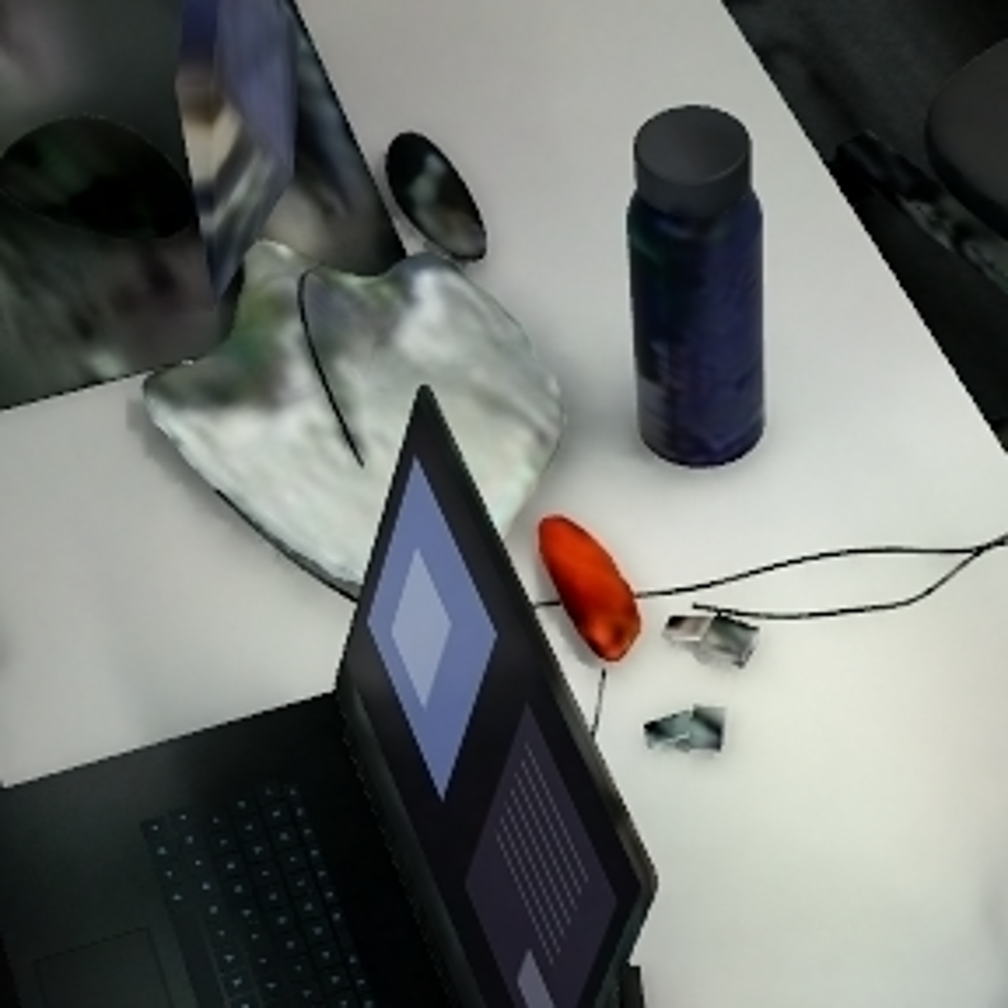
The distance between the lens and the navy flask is 7 ft.
